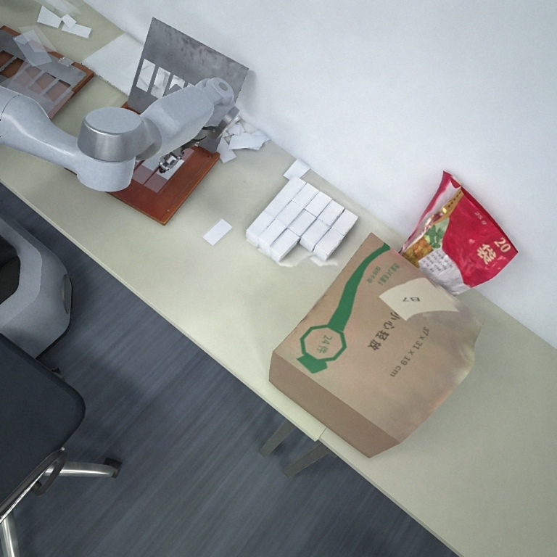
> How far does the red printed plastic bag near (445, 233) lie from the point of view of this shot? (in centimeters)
approx. 130.6 cm
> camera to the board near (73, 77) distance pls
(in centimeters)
approx. 152.5 cm
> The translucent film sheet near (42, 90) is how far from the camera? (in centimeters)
approx. 148.4 cm
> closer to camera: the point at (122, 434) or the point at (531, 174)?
the point at (531, 174)
